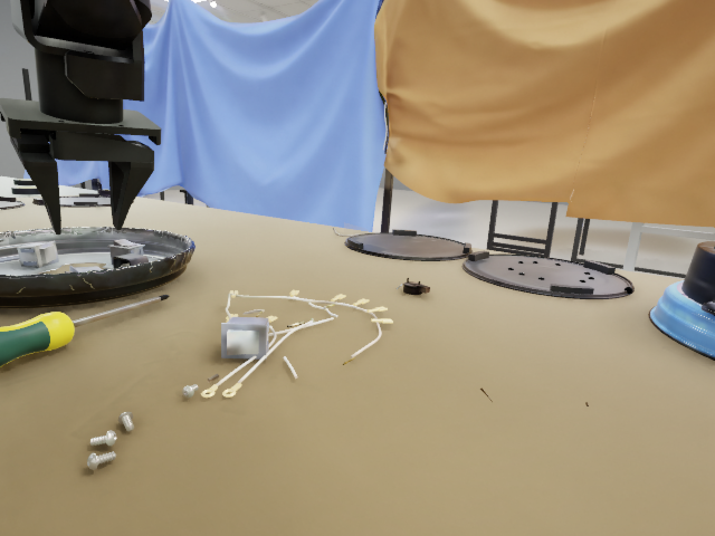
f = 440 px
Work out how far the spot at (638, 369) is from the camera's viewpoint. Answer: 0.315 m
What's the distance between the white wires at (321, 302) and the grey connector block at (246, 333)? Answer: 0.121 m
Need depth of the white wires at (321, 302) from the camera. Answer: 0.406 m
